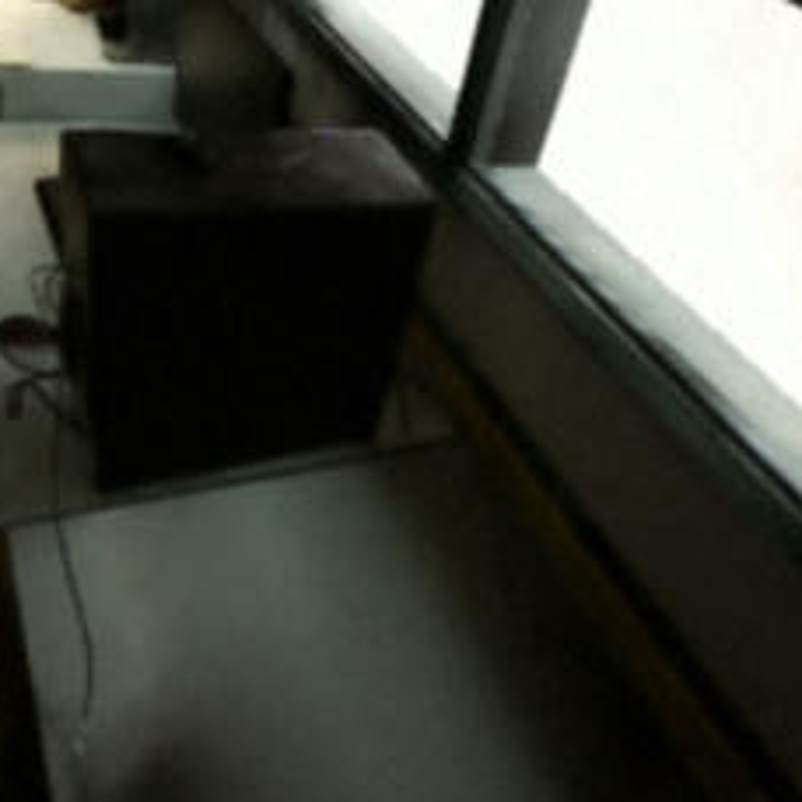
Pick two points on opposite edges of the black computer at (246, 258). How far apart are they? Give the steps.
Actual size: about 51.7 cm
Edges: (246, 133), (246, 465)
Size in the image = 465 - 133 = 332 px
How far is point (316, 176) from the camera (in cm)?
115.0
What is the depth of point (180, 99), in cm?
182.6
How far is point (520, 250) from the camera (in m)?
1.31
